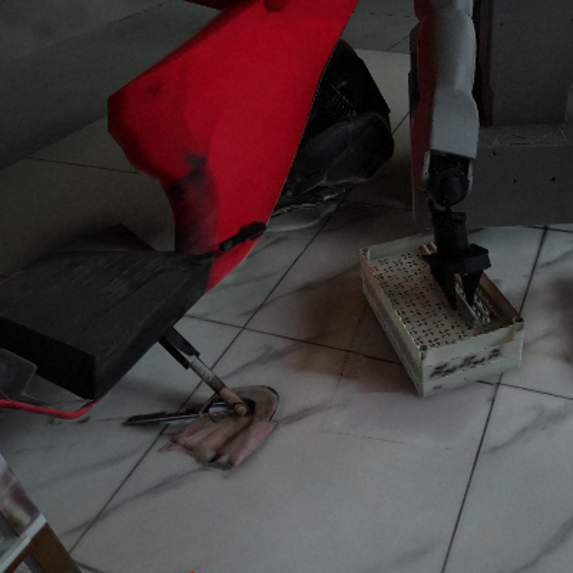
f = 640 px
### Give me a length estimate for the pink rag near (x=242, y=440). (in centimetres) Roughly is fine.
15 cm.

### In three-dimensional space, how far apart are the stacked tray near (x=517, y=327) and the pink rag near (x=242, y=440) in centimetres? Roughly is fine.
49 cm.

